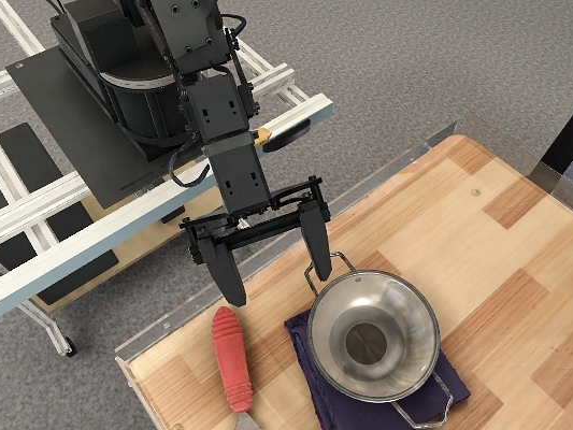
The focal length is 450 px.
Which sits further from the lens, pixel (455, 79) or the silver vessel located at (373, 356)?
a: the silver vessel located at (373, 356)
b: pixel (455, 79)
b
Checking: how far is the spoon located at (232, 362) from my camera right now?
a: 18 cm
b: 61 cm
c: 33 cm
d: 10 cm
c
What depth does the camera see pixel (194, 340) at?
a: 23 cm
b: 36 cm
b
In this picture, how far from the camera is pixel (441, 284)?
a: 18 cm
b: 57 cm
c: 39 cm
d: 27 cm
c
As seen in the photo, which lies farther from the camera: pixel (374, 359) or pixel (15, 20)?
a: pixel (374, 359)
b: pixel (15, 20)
b
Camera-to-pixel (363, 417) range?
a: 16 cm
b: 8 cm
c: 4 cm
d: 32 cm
d
